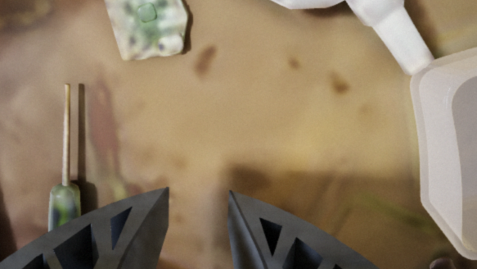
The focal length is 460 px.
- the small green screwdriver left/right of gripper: Left.
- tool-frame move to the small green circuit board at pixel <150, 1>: Left: 1.3 centimeters; up: 5.6 centimeters; forward: 2.9 centimeters.
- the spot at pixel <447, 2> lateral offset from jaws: Right: 7.6 centimeters.
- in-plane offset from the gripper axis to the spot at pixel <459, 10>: Right: 8.0 centimeters; up: 5.2 centimeters.
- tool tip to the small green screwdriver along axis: 1.8 centimeters.
